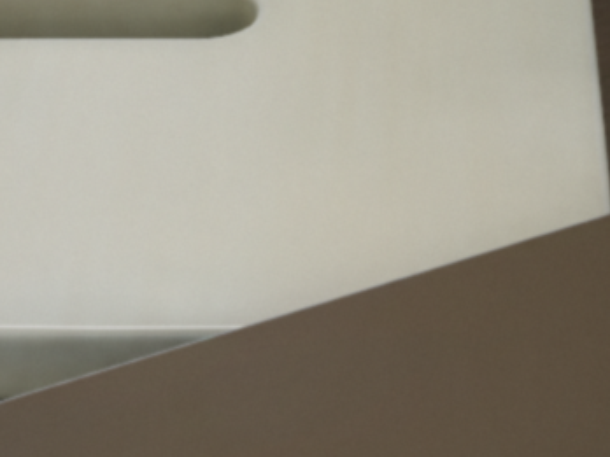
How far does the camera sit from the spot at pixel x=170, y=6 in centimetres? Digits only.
41.6

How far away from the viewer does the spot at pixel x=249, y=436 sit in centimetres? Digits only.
29.8

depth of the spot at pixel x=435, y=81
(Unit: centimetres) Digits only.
39.0

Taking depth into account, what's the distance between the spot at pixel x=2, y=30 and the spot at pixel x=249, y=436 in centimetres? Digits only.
13.5

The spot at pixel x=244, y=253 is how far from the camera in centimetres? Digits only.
35.6

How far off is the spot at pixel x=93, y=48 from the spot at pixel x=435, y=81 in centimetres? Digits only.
4.5

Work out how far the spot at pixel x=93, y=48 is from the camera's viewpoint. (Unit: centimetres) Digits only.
39.9

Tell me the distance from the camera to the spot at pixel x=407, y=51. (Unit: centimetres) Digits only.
39.7

